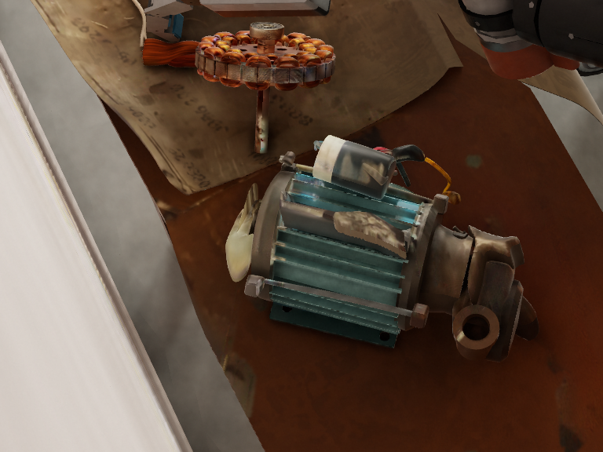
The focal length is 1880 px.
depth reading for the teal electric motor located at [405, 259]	1.6 m.
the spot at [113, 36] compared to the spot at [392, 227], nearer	The spot at [392, 227].
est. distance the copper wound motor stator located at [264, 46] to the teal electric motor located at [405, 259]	0.3 m.
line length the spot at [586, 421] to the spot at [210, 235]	0.4 m.
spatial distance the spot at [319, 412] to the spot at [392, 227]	0.2 m.
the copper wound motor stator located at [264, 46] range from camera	1.7 m.
